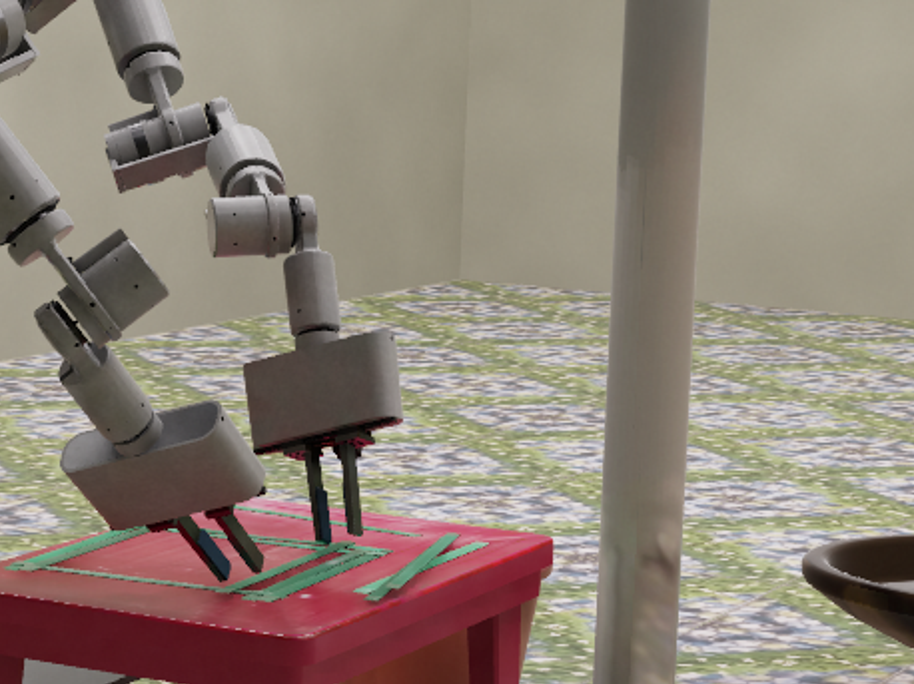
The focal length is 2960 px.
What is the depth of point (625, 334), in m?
3.782
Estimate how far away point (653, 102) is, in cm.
372.0
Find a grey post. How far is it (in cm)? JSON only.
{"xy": [639, 605], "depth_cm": 382.8}
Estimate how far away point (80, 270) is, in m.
2.516
